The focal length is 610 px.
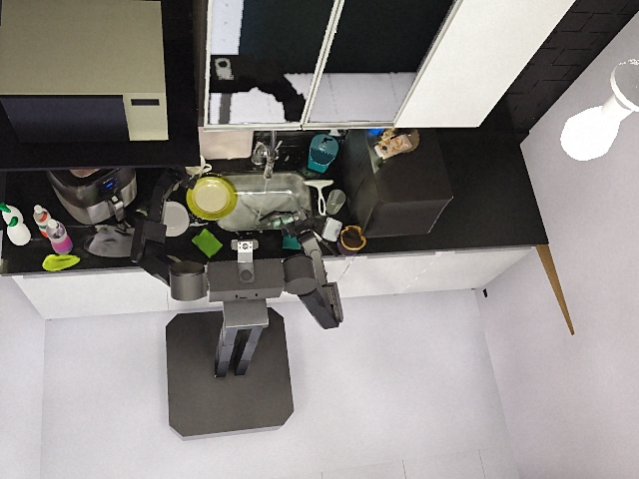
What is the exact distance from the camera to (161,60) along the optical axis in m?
1.81

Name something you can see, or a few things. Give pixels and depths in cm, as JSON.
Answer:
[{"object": "drinking glass", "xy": [334, 200], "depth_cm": 280.8}, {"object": "air fryer", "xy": [100, 194], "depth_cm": 237.0}, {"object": "large black appliance", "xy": [416, 183], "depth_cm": 247.5}, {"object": "grey cloth", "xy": [103, 246], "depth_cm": 252.2}, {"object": "purple drink bottle", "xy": [59, 242], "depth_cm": 239.6}]

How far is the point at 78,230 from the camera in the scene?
8.387ft

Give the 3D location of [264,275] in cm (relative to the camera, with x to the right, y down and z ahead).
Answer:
(-19.4, 12.8, 213.6)

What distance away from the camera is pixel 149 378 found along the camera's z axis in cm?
319.2

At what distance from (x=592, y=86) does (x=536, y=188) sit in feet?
1.98

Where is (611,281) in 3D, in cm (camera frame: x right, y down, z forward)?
(123.7, 18.0, 258.1)

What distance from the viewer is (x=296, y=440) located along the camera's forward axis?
3.21 meters

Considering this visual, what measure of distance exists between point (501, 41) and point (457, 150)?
1272mm

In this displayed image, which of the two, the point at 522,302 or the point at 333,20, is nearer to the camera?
the point at 333,20

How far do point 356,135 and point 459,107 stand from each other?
574 mm

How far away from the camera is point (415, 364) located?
138.17 inches

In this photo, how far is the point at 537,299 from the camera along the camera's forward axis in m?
3.12

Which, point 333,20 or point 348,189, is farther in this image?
point 348,189

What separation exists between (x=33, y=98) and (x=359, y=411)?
7.713 feet

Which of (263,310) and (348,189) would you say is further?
(348,189)

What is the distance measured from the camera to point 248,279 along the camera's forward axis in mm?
2118

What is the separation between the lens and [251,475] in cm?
310.3
